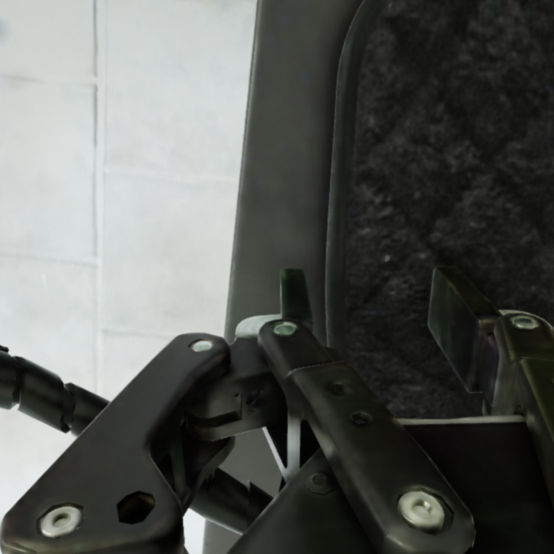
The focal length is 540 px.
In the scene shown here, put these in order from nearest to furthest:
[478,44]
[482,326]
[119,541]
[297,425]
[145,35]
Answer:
[119,541] → [297,425] → [482,326] → [478,44] → [145,35]

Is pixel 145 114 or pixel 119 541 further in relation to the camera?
pixel 145 114

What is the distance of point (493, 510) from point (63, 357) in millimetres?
1060

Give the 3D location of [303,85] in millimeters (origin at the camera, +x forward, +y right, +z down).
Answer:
(160, 8, -57)

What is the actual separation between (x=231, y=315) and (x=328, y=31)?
3.80 inches

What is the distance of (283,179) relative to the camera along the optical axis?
170mm

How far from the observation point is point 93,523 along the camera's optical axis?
7.2cm

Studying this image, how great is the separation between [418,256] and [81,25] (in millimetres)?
814

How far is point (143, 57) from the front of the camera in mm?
832

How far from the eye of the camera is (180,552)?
7.6cm

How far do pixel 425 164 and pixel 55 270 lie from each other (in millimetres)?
914

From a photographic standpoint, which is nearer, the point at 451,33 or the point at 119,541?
the point at 119,541

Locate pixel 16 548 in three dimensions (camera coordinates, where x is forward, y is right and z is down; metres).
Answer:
(0.069, -0.033, 0.035)

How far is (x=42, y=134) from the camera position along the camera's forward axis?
870 mm

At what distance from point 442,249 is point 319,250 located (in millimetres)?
40

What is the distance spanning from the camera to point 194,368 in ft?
0.349

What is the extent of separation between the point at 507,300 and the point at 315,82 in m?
0.097

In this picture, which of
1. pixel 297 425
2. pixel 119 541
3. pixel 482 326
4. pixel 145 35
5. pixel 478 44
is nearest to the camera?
pixel 119 541

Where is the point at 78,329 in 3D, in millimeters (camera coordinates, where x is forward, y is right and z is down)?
(1012, -372, 99)

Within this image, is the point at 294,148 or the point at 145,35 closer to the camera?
the point at 294,148

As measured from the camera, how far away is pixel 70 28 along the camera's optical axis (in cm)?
81.1

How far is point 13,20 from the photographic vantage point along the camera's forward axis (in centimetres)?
80.3

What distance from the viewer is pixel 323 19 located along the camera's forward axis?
15.3cm
